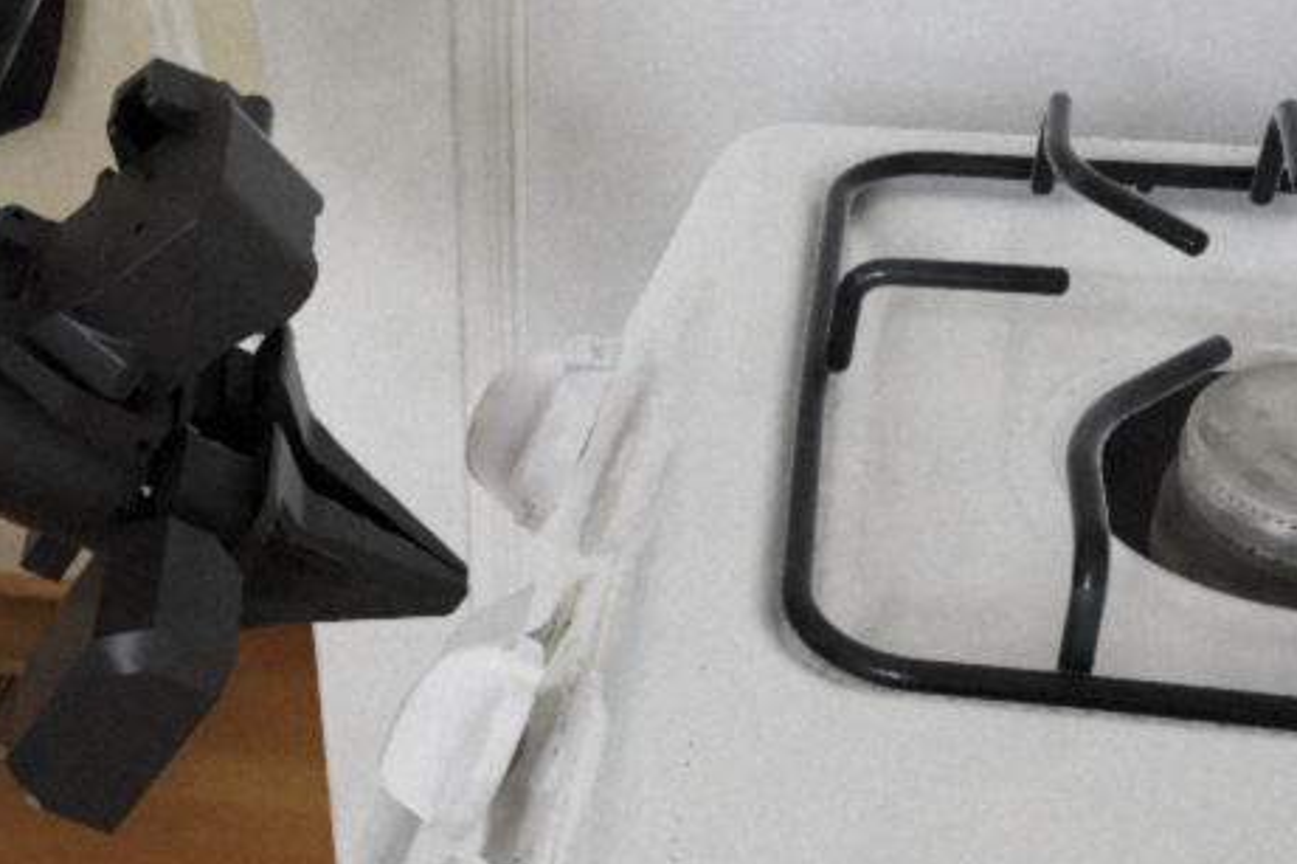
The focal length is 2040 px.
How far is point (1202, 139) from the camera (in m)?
0.67
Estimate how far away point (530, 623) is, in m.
0.57
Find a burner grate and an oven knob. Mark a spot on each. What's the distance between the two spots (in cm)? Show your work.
Burner grate: pixel (1289, 713), depth ≈ 38.5 cm
Oven knob: pixel (552, 417), depth ≈ 55.4 cm
Offset across the image ≈ 14.0 cm
Depth offset = 55.4 - 38.5 = 16.9 cm
Distance = √(offset across the image² + depth offset²) = √(14.0² + 16.9²) = 21.9 cm
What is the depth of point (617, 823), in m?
0.38
